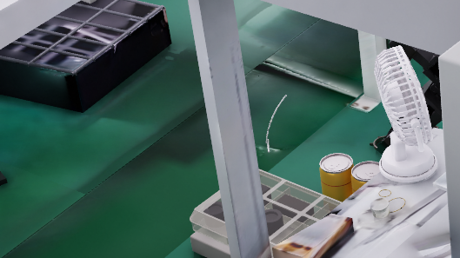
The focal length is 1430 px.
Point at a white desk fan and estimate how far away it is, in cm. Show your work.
Pixel: (396, 165)
Edge pixels: (401, 47), (409, 182)
Apparent span = sqrt((409 - 401)**2 + (182 - 47)**2) = 135 px
Physical span ~ 21.3 cm
Depth = focal length * physical span / apparent span = 1430 * 21.3 / 135 = 225.6 cm
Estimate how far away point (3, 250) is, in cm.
239.0
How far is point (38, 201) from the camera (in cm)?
250.1
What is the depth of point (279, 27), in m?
2.94
